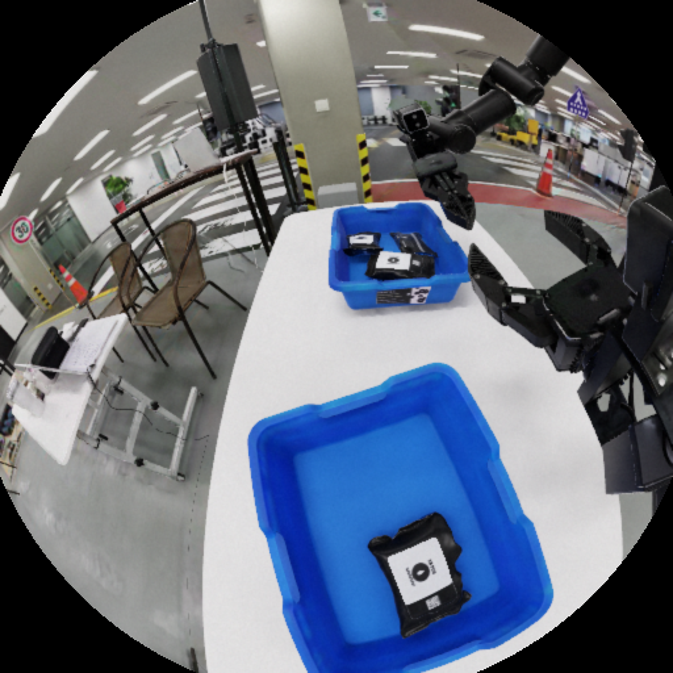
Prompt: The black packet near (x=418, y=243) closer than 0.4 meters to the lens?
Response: No.

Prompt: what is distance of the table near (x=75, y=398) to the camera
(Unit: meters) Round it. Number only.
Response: 0.48

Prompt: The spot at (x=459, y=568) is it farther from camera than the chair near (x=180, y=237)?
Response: No.

